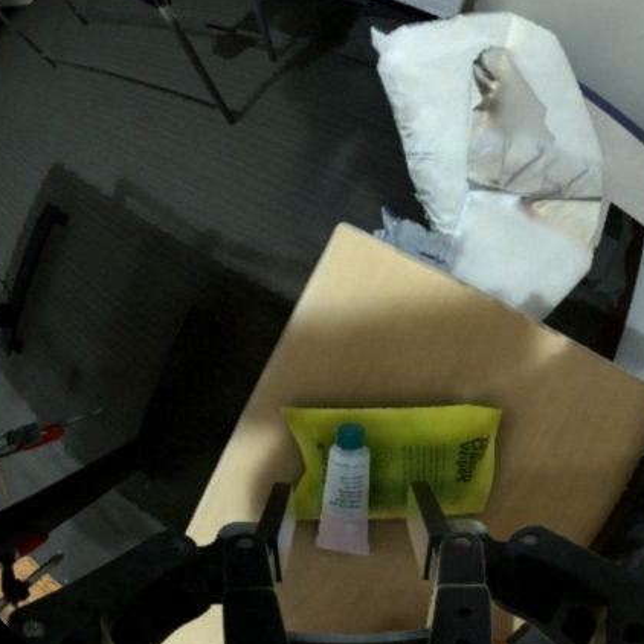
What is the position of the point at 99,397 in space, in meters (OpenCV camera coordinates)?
(-0.753, 0.287, 0.987)

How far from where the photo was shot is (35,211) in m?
0.999

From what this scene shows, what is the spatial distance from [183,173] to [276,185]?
0.317 metres

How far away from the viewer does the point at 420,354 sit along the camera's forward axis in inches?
5.97

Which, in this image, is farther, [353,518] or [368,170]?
[368,170]

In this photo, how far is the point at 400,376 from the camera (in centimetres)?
15.3

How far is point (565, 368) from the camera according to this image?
0.478 feet

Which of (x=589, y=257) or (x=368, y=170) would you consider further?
(x=368, y=170)

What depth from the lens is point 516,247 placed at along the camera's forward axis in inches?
23.31

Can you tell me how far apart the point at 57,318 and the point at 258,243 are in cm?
83.0

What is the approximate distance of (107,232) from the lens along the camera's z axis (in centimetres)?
96.7

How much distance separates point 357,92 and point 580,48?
0.783 meters

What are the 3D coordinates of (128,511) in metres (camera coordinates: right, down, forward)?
(-0.704, 0.727, 0.997)

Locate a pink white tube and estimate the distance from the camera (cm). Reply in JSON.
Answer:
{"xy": [345, 481], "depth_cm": 12.7}

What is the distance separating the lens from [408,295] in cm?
15.1

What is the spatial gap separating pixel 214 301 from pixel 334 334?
84.9cm

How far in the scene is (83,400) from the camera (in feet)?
3.264

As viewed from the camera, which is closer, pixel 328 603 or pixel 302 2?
pixel 328 603
